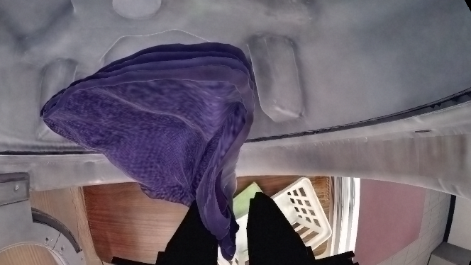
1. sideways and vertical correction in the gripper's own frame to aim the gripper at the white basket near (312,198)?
right 11.1cm; down 9.5cm
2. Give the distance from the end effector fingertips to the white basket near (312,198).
17.1cm
